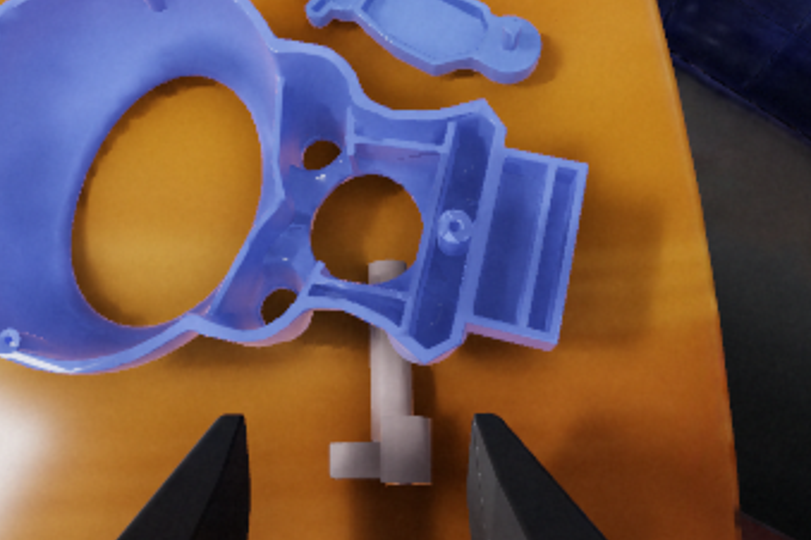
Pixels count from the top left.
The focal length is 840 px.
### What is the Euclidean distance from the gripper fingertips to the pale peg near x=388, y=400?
0.017 m.

